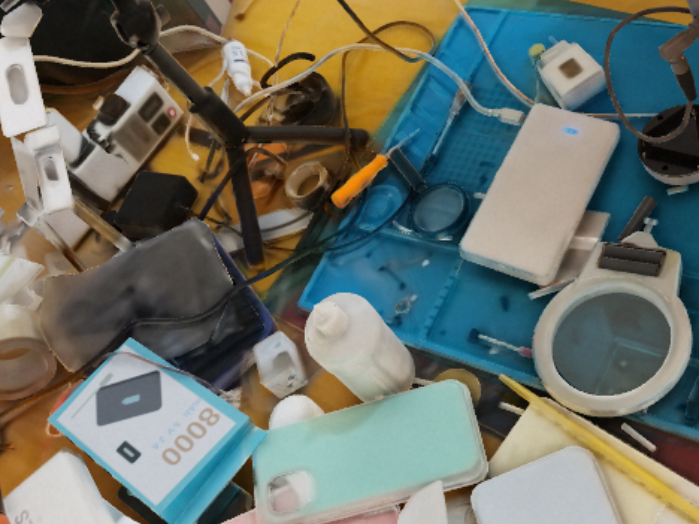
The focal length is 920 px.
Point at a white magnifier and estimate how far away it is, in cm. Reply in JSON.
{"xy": [610, 350], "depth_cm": 65.9}
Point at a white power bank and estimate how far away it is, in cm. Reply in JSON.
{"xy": [510, 232], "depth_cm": 71.9}
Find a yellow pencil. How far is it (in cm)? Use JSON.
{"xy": [559, 417], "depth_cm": 65.1}
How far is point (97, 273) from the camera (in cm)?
85.4
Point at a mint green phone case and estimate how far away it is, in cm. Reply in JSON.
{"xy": [368, 442], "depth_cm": 69.2}
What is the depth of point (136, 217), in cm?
91.3
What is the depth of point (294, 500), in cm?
67.9
